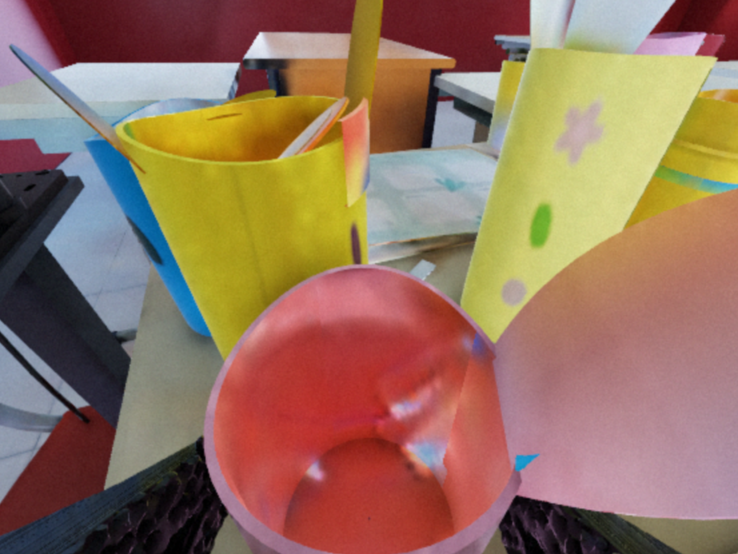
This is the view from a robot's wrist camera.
<question>Which is the closer of the two, the bright yellow cup located at 266,195 or the spot at 206,309?
[a] the bright yellow cup located at 266,195
[b] the spot at 206,309</question>
<answer>a</answer>
<question>Could you work out the distance between the spot at 562,64 and the bright yellow cup located at 266,195?
[a] 109 mm
[b] 47 mm
[c] 72 mm</question>
<answer>a</answer>
<question>Does the camera see the spot at 212,434 from a shorter distance than the spot at 683,82?
[a] No
[b] Yes</question>
<answer>b</answer>
<question>How far into the scene is the spot at 204,281, counting from the camera?
[a] 95 mm
[b] 178 mm</question>
<answer>a</answer>
